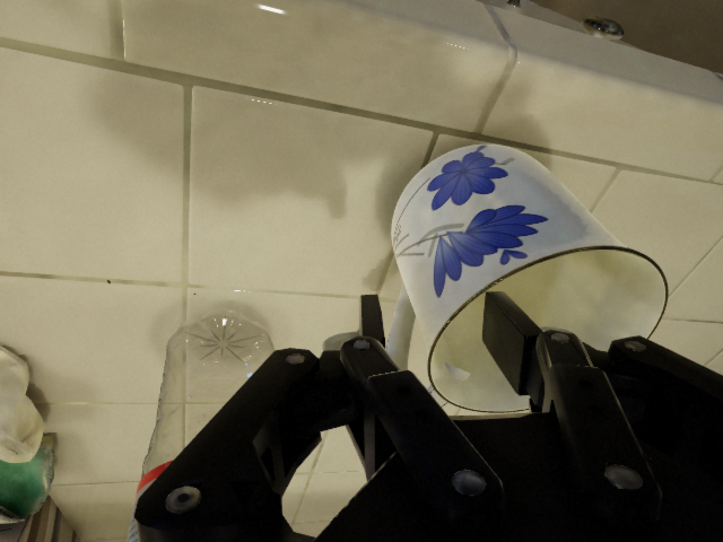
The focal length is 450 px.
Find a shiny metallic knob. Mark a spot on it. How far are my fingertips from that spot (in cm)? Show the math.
Where the fingertips would meet: at (429, 314), depth ≈ 17.4 cm
Shiny metallic knob: at (610, 28), depth ≈ 31.3 cm
Ahead = object depth − fingertip depth = 31.3 − 17.4 = 13.9 cm
Right of the fingertips ≈ 14.8 cm
Down from the fingertips ≈ -18.6 cm
Total distance = √(ahead² + right² + down²) = √(13.9² + 14.8² + (-18.6)²) = 27.5 cm
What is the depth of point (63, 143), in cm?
18.7
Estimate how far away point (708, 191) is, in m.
0.269
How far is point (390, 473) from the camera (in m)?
0.086
